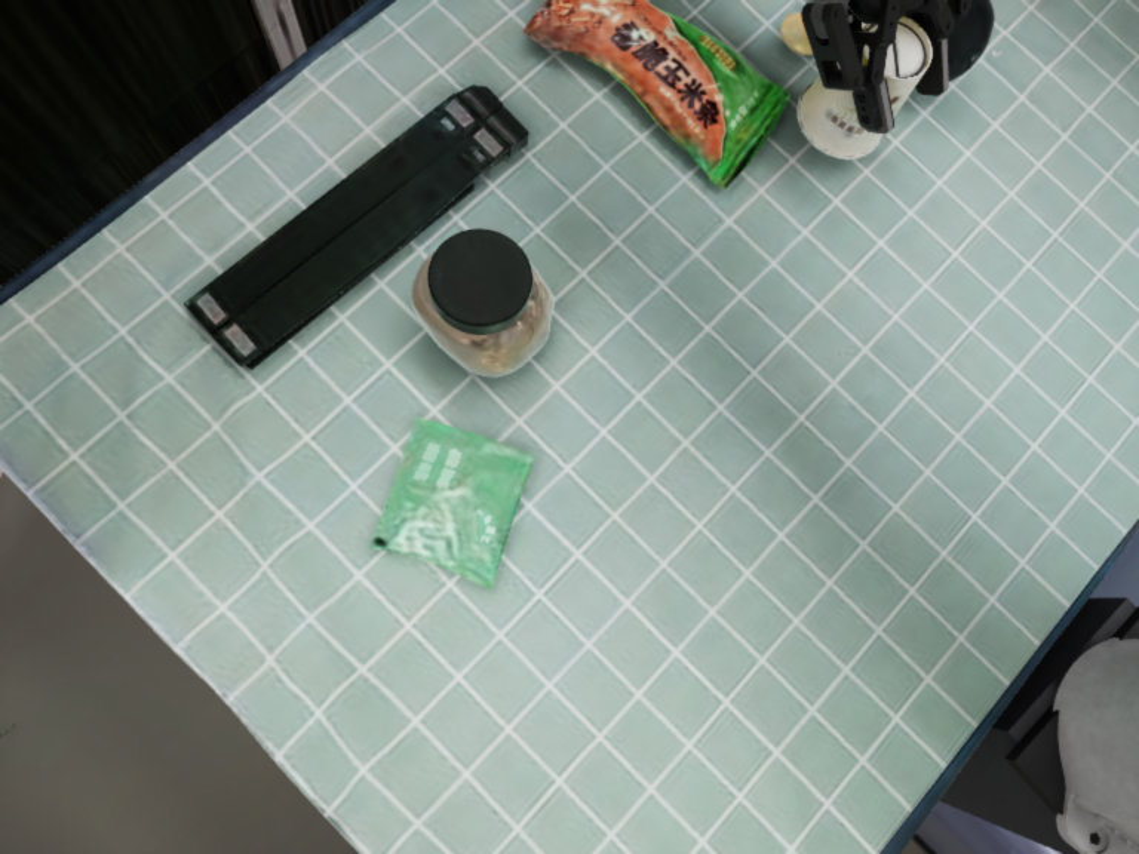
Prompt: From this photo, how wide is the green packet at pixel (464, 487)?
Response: About 86 millimeters.

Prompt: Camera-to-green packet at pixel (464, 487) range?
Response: About 560 millimeters.

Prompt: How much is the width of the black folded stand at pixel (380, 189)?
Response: About 66 millimeters.

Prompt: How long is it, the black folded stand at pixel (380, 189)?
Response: About 269 millimeters.

